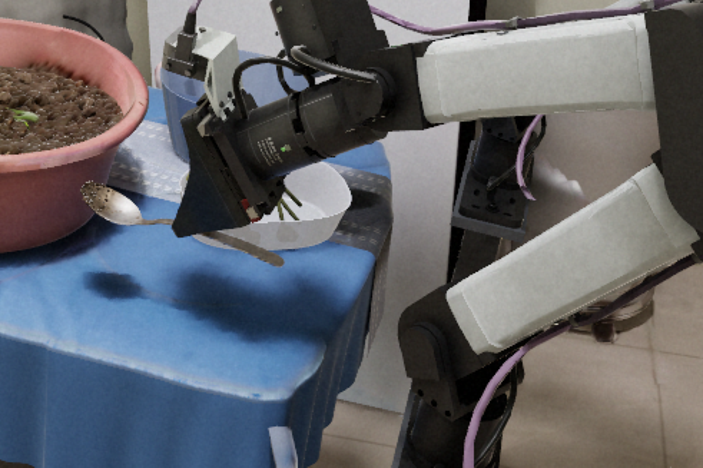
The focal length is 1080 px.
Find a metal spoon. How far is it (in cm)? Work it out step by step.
Pixel: (110, 199)
Opposite edges: (80, 189), (150, 224)
Apparent span = √((150 − 80)² + (224 − 189)²) = 78 px
True span ≈ 6.7 cm
Distance = focal length × true span / apparent span = 1080 × 6.7 / 78 = 92.8 cm
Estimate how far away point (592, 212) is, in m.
0.651
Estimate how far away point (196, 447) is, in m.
0.921
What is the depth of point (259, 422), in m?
0.899
